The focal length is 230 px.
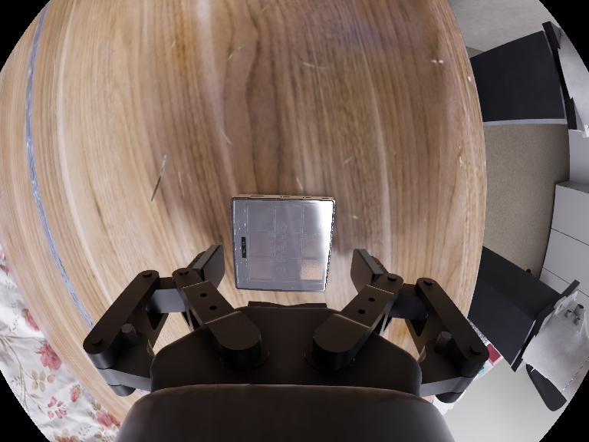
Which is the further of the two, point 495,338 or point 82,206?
point 495,338

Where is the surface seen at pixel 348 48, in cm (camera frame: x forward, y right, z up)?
(12.5, 3.8, 12.2)

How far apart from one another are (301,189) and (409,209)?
8.5cm

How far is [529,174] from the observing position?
1.006 meters

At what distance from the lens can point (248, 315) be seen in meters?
0.075

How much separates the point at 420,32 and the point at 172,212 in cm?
24.6

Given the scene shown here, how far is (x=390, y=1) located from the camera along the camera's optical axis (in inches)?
4.35

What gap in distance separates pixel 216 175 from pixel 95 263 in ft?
0.552

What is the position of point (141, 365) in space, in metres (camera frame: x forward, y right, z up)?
(0.051, -0.049, -0.046)

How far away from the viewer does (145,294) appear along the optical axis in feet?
0.256

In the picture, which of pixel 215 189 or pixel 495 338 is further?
pixel 495 338

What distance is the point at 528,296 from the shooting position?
28.5cm

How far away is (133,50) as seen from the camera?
0.116m

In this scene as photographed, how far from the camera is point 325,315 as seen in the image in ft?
0.255

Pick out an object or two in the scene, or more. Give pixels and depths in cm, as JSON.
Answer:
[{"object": "eyeshadow palette", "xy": [269, 225], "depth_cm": 14.6}]

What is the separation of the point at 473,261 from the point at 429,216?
8.4 cm

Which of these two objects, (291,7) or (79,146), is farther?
(79,146)

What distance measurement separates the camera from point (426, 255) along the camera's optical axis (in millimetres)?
170
